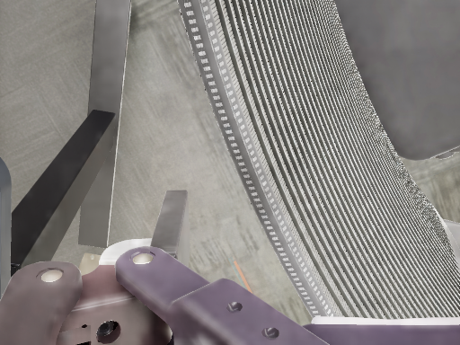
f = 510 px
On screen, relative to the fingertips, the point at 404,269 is lower.
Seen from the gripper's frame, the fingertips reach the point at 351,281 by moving 3.9 cm right, 9.3 cm down and 9.0 cm forward.
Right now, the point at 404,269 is 22.1 cm from the gripper tips.
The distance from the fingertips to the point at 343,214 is 13.8 cm.
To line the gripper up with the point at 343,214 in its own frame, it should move 3.7 cm right and 6.4 cm down.
